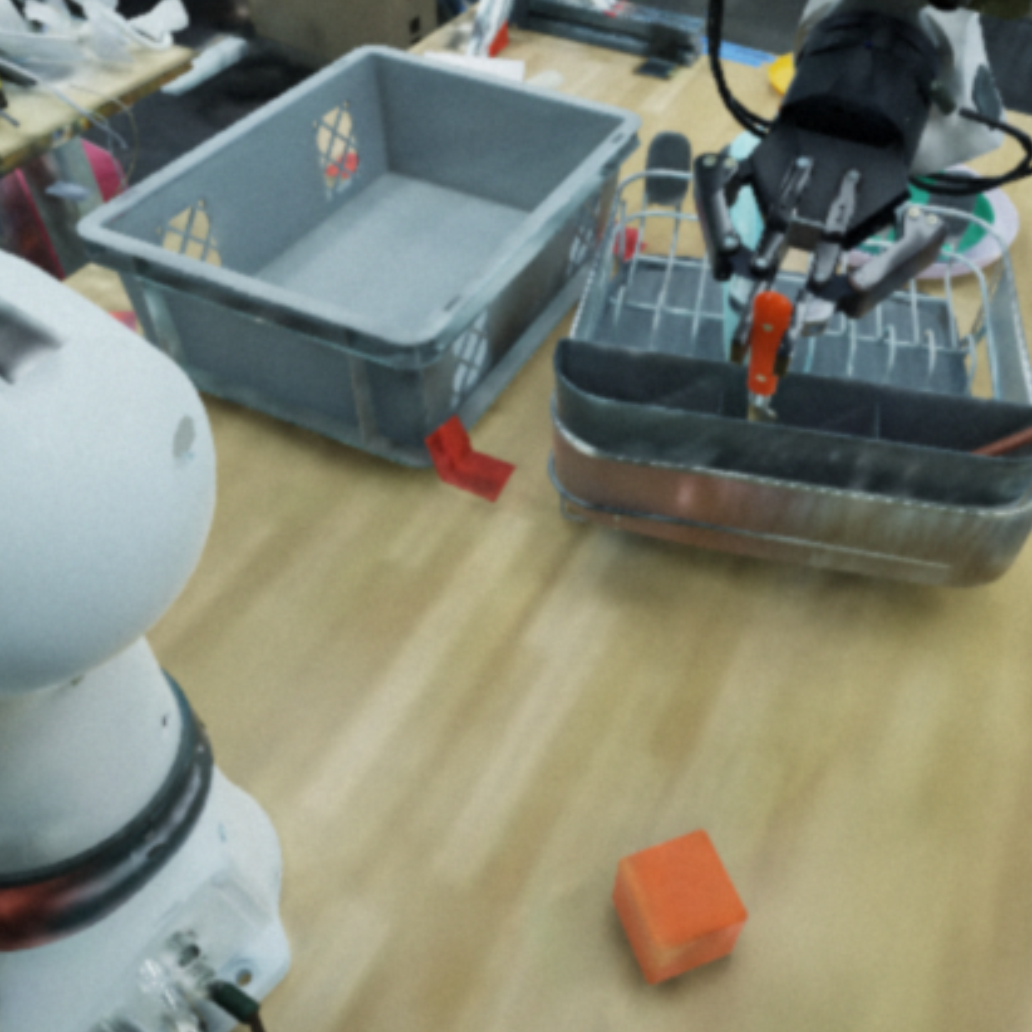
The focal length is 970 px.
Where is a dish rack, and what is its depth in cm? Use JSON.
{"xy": [892, 546], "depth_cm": 60.1}
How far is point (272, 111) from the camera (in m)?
0.838
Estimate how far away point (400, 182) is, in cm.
100.5
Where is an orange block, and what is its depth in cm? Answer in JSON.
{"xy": [656, 885], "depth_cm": 48.7}
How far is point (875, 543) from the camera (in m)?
0.602
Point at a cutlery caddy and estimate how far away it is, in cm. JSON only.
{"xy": [862, 415], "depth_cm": 60.6}
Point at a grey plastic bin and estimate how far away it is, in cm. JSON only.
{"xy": [392, 320], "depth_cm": 85.4}
